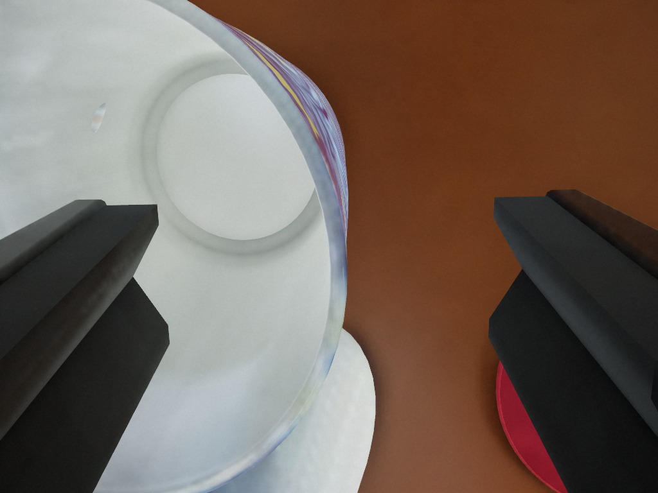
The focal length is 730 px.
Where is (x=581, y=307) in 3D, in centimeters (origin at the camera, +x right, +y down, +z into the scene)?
(2.3, 0.6, 6.7)

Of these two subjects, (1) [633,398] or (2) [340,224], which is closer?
(1) [633,398]

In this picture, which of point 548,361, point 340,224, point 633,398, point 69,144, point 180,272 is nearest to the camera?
point 633,398

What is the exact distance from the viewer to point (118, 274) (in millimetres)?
87

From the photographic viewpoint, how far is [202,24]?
10.7cm

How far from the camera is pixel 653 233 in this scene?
8.0 cm

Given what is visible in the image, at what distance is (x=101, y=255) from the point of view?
3.14 inches

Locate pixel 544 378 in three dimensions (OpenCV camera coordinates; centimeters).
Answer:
(2.5, 1.5, 8.5)

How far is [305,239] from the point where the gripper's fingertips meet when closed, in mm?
107

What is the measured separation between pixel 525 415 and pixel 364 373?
5.3 cm

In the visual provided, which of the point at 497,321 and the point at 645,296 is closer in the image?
the point at 645,296

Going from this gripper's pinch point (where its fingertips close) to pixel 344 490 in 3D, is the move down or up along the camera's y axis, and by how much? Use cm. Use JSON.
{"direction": "down", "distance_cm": 5.9}

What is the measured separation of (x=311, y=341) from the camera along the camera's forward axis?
0.133 metres

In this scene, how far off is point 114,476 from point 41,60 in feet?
0.291

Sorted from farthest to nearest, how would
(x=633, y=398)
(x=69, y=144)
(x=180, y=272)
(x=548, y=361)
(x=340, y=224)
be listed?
1. (x=180, y=272)
2. (x=69, y=144)
3. (x=340, y=224)
4. (x=548, y=361)
5. (x=633, y=398)

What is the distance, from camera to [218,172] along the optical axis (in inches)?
8.71

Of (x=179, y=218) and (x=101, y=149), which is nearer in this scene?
(x=101, y=149)

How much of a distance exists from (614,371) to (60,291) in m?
0.052

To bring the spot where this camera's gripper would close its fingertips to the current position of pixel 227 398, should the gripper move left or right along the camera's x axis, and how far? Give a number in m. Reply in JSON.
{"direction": "left", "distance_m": 0.021}

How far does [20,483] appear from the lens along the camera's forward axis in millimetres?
63

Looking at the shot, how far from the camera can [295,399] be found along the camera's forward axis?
12.4 cm

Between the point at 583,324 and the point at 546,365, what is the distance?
0.062ft

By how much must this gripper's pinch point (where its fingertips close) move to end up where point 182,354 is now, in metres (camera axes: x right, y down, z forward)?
(-0.036, 0.023, 0.070)

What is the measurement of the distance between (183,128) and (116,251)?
141 millimetres

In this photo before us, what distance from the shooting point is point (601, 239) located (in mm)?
82

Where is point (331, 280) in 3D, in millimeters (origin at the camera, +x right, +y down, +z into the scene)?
(0, 5, 115)

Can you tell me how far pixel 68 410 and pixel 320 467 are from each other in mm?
105
